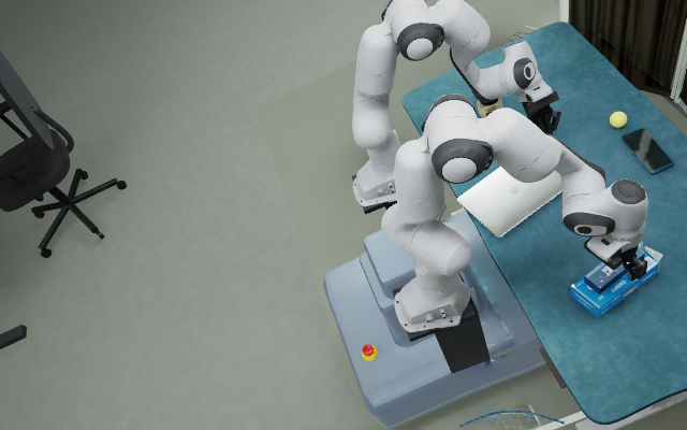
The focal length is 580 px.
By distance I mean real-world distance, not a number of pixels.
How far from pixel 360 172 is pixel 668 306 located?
39.52 inches

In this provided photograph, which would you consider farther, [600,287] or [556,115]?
[556,115]

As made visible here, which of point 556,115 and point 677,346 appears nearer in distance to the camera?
point 677,346

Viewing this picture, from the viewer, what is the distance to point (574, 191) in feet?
4.402

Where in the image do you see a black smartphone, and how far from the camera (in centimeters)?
(653,154), 177.3 centimeters

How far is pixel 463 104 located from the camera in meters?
1.205

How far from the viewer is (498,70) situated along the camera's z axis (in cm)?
170.1

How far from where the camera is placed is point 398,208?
1.349 meters

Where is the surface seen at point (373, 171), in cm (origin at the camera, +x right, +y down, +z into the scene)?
(9.9, -14.5, 192.7)

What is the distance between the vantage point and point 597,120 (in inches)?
75.50

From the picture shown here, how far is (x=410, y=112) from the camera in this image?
86.58 inches

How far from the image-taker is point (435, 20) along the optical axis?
1.461 meters

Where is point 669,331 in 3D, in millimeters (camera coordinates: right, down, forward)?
(836, 299, 1479)

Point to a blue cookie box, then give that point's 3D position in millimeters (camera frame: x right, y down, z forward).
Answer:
(592, 303), at (656, 234, 1521)

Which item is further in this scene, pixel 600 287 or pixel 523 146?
pixel 600 287

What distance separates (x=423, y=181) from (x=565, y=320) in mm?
658

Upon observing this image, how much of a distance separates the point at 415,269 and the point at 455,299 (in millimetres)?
166

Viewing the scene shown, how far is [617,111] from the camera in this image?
191.5 cm

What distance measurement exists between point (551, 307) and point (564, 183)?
1.317ft
